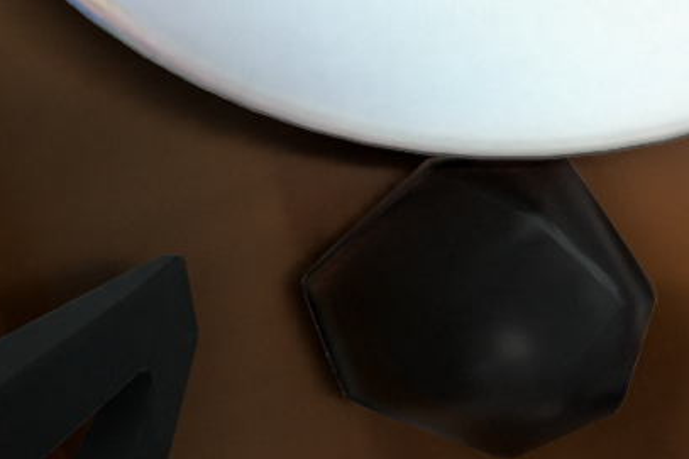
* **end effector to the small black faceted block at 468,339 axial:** 7 mm
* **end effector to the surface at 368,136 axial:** 8 mm
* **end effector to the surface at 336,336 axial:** 9 mm
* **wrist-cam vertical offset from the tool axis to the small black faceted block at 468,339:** 12 mm down
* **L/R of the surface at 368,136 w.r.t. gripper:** Left
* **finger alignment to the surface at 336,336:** 24 mm to the left, 15 mm down
